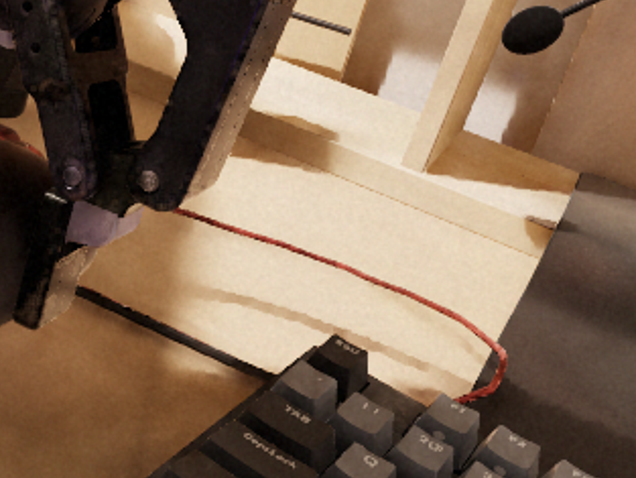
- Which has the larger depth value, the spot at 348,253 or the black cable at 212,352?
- Seen from the camera, of the spot at 348,253 and the black cable at 212,352 the further one is the spot at 348,253.
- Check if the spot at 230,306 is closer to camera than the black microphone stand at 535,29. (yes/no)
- yes
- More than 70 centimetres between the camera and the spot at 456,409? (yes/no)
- no
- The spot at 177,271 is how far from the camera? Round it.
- Seen from the camera, the spot at 177,271 lies at a depth of 40 centimetres.
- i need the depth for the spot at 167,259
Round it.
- The spot at 167,259 lies at roughly 41 centimetres from the camera.
